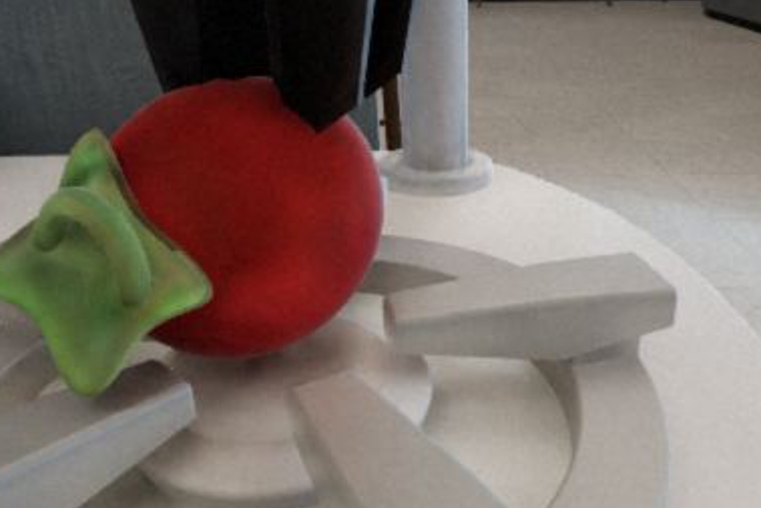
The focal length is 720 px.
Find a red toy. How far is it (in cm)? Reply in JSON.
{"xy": [211, 187], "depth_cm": 10.1}
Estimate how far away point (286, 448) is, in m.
0.109
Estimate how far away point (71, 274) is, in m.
0.100
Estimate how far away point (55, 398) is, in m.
0.101
